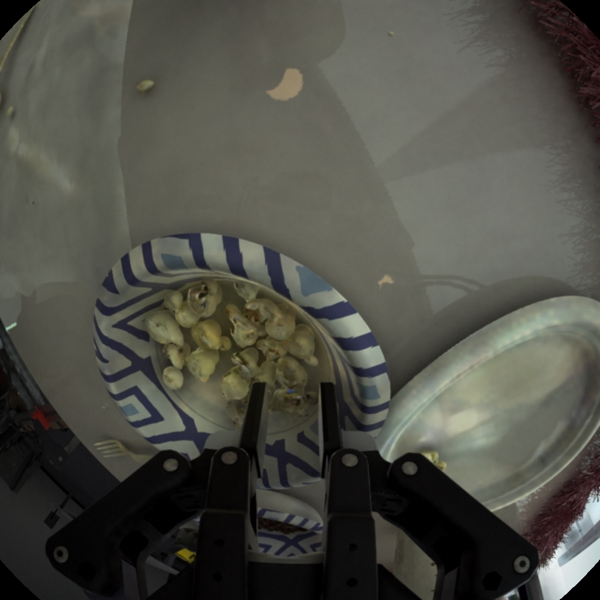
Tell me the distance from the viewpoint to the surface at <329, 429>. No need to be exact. That's 9 cm.
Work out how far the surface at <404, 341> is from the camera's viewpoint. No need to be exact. 13 cm.
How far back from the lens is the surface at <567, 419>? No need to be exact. Depth: 13 cm.
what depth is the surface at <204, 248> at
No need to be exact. About 9 cm.
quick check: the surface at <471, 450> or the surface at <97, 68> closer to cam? The surface at <97, 68>, it seems.
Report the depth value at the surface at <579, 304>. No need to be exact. Its depth is about 9 cm.
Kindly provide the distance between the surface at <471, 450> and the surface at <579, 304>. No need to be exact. Roughly 13 cm.
